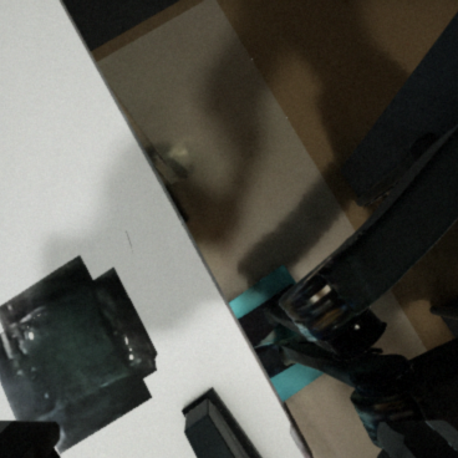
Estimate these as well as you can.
- required lateral move for the black stapler at (202, 428): Left.
- L/R offset from the jaws to the point at (202, 411): 1.3 centimeters to the left.
- fingertip offset to the point at (106, 90): 11.6 centimeters to the left, 19.3 centimeters up, 26.4 centimeters forward.
- measured depth of the black stapler at (202, 428): 24.8 centimeters.
